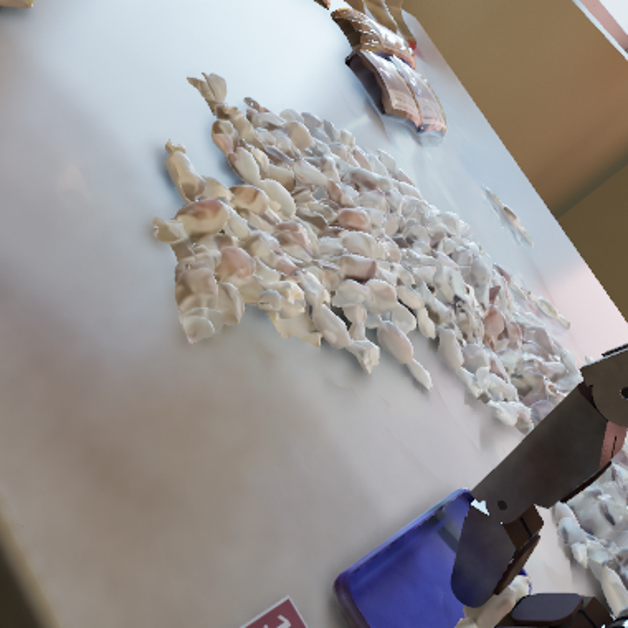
**Question:** From the camera, how far is the candy packet at pixel [377, 81] (millimeters)?
**Answer:** 849mm

**Question:** From where this photo was taken, how far away is the loose white candy at pixel [276, 192] (millimeters)?
**Answer:** 540mm

**Question:** Distance to pixel [451, 328] exceeds distance to pixel [290, 314] by how much (millimeters)?
**Answer:** 140mm

**Question:** How far away from the viewer does pixel [559, 440] sit (millimeters)?
**Answer:** 321mm

**Question:** Find the distance between the candy packet at pixel [377, 81] and the loose white candy at pixel [276, 192]. Measure in millimeters.
**Answer:** 360mm

**Question:** Of pixel [494, 91] and pixel [518, 539], which has the smaller depth?
**Answer:** pixel [518, 539]

